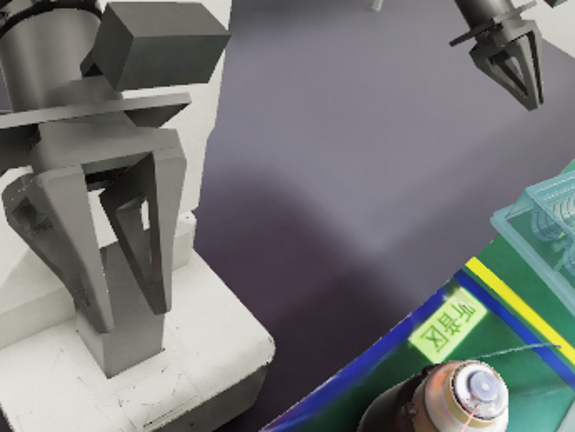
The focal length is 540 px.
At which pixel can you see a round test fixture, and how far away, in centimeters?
(399, 417), 33.4 centimeters

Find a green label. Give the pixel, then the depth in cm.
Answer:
(449, 336), 46.4 cm

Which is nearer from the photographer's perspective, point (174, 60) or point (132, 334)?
point (174, 60)

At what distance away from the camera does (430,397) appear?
0.32 metres

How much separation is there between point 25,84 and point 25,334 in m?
0.79

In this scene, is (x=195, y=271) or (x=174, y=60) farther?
(x=195, y=271)

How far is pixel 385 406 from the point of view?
35.3 cm

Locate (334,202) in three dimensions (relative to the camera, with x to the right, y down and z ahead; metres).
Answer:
(0.151, -0.043, 1.750)

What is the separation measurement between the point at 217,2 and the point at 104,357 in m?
0.60

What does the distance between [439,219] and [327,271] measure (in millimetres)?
520

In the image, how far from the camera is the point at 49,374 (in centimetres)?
84.5

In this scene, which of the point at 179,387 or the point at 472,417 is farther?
the point at 179,387

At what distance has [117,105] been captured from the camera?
0.770ft

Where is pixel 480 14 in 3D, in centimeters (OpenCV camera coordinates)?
(20.6, -20.5, 51.2)

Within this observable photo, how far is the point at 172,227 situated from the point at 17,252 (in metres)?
0.67

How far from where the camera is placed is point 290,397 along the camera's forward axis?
1.20 meters

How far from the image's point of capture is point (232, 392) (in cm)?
95.3

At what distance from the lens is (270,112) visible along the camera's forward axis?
2072 mm

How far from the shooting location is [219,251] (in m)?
1.49
